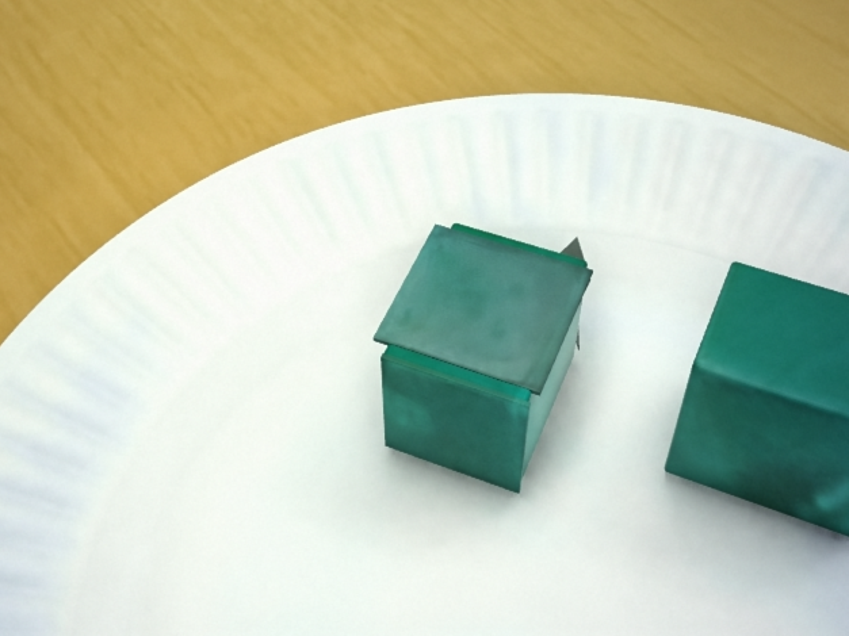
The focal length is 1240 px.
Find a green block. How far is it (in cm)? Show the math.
Location: (492, 352)
Opposite edges: (433, 462), (513, 239)
Size in pixels = sqrt((513 - 433)**2 + (462 - 239)**2) = 237 px
Real size ~ 4.2 cm
Depth = focal length * real size / size in pixels = 1240 * 4.2 / 237 = 22.0 cm
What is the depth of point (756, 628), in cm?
20.3
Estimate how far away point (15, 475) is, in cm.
21.6
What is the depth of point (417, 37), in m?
0.305
